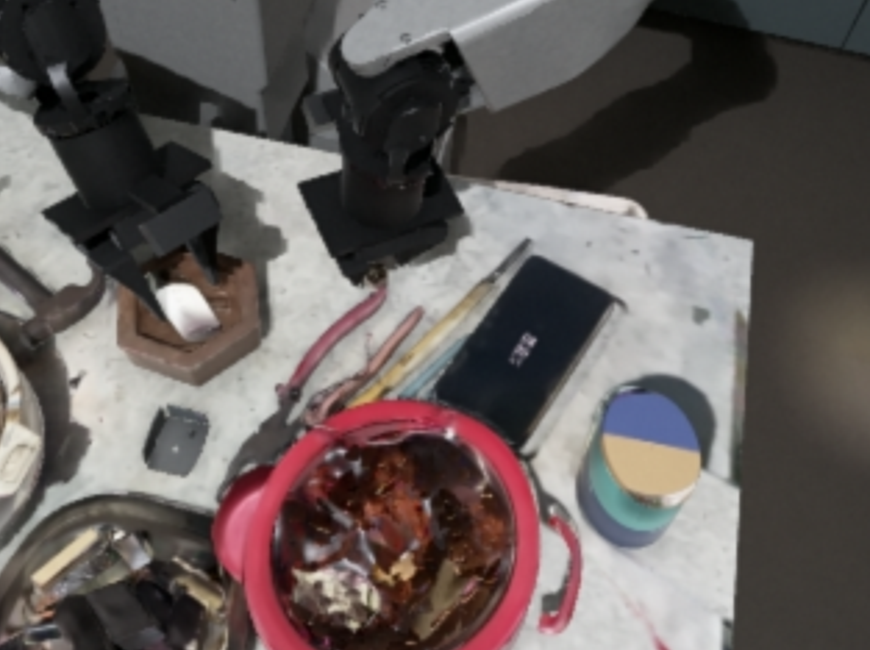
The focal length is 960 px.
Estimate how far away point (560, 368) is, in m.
0.748
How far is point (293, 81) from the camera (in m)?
1.210
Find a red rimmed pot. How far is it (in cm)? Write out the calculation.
Location: (237, 551)
Endpoints: (255, 629), (530, 488)
Span in pixels = √((530 - 255)² + (629 - 488)²) = 309 px
True span ≈ 18.4 cm
Distance = focal length · true span / span in pixels = 960 · 18.4 / 309 = 57.2 cm
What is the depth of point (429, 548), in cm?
61.2
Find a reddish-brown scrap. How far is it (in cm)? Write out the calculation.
Location: (384, 473)
Endpoints: (311, 474), (466, 628)
Span in pixels = √((466 - 311)² + (628 - 474)²) = 218 px
True span ≈ 13.8 cm
Distance = focal length · true span / span in pixels = 960 · 13.8 / 218 = 60.8 cm
